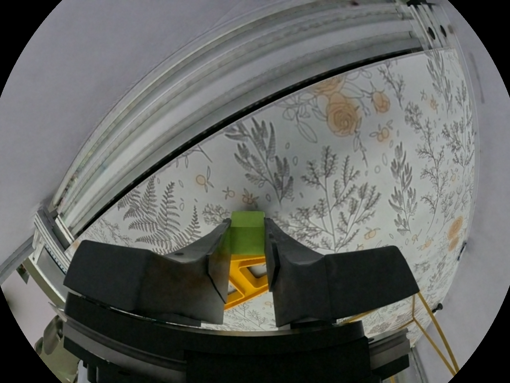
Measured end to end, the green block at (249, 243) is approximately 34 mm.
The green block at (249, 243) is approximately 24 mm in width.
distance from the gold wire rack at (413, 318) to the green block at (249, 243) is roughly 456 mm
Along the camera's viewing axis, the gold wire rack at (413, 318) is 244 mm out.
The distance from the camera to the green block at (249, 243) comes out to 132 mm.
